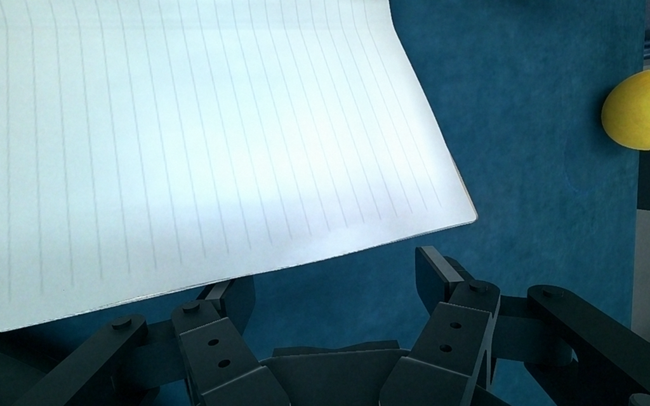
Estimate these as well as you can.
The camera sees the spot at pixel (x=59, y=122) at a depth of 0.123 meters.
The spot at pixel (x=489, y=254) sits 0.270 meters from the camera.
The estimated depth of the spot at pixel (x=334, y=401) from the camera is 0.065 meters.
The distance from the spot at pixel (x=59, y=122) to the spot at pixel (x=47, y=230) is 0.041 meters.
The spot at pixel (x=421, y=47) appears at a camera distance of 0.222 meters.
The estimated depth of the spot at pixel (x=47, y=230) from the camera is 0.109 meters.
